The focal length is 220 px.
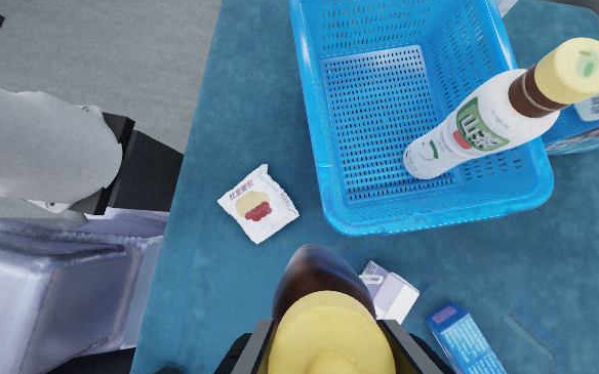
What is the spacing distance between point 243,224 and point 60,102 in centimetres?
31.1

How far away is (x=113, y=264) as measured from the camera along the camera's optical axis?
46.3 cm

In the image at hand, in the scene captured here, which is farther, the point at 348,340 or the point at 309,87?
the point at 309,87

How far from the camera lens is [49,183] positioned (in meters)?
0.324

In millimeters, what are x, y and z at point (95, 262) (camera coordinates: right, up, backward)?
(-374, -142, -428)

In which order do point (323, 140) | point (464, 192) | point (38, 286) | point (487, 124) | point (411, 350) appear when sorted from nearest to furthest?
point (411, 350) < point (487, 124) < point (323, 140) < point (464, 192) < point (38, 286)

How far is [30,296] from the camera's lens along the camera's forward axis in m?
0.348

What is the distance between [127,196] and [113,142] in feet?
0.310

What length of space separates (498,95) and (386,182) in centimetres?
19.1

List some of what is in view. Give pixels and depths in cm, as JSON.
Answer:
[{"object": "blue basket", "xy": [418, 209], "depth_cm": 26.7}, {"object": "white snack packet", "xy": [268, 217], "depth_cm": 33.5}, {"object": "white drink bottle", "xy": [514, 100], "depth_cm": 16.5}]

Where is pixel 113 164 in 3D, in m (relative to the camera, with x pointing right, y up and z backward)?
(-0.298, 0.036, -0.375)

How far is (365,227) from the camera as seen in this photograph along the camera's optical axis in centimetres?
24.3

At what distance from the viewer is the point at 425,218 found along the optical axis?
0.239m

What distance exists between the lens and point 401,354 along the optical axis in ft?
0.202

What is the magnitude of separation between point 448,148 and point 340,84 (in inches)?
8.66

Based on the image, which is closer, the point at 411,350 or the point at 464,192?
the point at 411,350

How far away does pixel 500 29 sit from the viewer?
269 mm

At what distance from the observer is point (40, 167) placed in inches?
11.85
